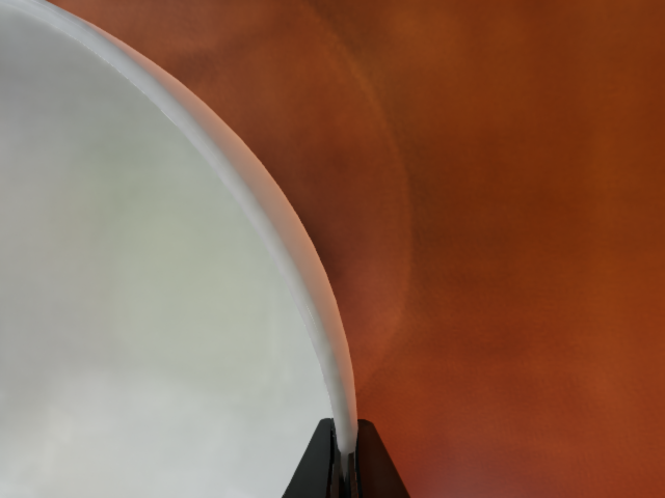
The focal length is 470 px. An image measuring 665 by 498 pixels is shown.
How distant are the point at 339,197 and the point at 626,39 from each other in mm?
79

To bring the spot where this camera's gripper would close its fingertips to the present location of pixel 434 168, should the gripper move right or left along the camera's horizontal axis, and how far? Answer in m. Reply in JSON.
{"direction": "right", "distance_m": 0.025}

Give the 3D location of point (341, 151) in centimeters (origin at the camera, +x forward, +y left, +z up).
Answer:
(13.5, -0.3, 2.8)

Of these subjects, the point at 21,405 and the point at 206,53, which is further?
the point at 21,405

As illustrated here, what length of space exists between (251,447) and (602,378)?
10.7cm

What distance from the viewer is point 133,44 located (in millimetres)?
152

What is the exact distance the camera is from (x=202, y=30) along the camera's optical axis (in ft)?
0.457

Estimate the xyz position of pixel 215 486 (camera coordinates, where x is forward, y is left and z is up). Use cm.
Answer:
(15.8, 3.9, -8.0)

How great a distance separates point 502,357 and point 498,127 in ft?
0.220

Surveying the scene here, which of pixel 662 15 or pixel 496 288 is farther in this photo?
pixel 496 288

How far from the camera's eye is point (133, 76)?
7.2cm

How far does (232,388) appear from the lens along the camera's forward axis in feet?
0.526

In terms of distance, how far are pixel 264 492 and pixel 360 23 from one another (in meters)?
0.136

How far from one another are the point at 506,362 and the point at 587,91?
0.077 meters

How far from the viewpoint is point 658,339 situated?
4.66 inches

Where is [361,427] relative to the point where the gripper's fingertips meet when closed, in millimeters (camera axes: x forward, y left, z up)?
(-5, -4, 6)

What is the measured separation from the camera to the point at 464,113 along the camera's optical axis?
0.117 m

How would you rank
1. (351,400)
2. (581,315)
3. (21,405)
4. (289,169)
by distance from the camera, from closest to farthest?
1. (351,400)
2. (581,315)
3. (289,169)
4. (21,405)

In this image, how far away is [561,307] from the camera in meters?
0.126

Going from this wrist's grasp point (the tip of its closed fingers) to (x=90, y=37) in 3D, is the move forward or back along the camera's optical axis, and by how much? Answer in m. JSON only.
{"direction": "back", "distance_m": 0.024}

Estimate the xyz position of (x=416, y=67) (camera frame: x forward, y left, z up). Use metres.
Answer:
(0.118, -0.021, 0.045)

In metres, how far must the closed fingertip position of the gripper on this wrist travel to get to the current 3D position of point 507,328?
0.064

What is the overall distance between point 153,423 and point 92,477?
0.091ft

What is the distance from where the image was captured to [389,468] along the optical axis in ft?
0.253

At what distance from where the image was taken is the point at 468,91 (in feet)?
0.376

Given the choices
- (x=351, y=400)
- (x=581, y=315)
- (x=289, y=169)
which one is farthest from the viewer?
(x=289, y=169)

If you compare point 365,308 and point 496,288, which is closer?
point 496,288
